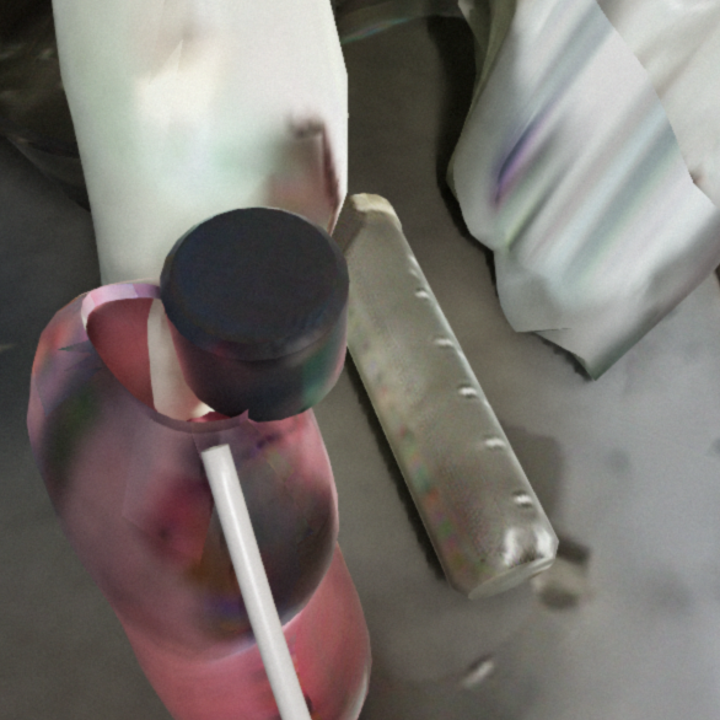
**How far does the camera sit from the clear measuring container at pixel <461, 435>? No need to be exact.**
12 inches

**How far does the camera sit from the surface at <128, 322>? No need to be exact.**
8 inches

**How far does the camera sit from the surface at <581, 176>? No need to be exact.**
13 inches

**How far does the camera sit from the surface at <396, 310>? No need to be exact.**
13 inches

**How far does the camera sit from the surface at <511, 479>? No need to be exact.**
12 inches

